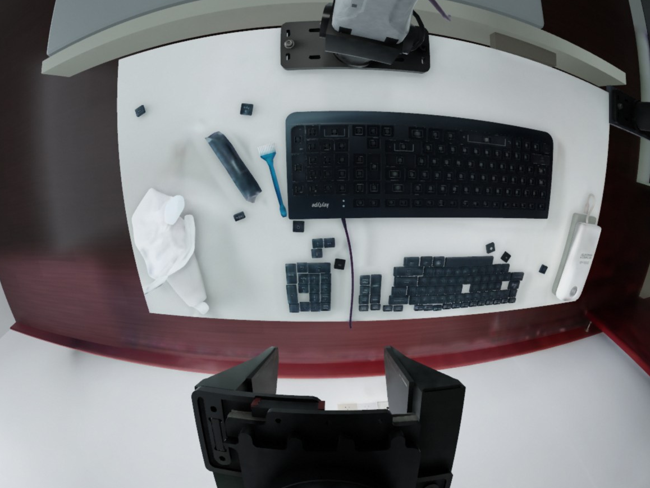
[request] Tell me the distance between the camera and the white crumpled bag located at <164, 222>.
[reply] Close to 388 millimetres.
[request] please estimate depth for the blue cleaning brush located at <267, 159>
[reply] I'd estimate 385 millimetres.
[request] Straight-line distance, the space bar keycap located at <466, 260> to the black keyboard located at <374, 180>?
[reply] Estimated: 201 millimetres.
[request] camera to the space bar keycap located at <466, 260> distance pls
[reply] 430 millimetres.
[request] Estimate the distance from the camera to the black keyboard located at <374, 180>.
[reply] Looks like 383 millimetres.
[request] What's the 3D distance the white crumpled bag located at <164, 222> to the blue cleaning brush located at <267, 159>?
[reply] 179 millimetres
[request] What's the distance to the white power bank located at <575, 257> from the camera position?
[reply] Roughly 400 millimetres from the viewpoint.
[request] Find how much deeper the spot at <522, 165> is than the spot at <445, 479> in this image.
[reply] That's about 269 millimetres.
